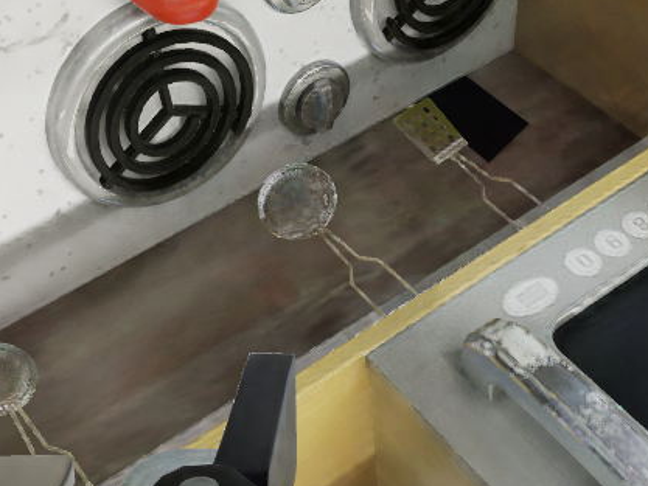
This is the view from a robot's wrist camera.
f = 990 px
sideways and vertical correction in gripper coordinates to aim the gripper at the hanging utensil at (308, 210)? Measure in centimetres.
Left 7.7 cm, down 9.4 cm.
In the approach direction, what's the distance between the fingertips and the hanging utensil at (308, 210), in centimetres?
Approximately 39.0 cm.
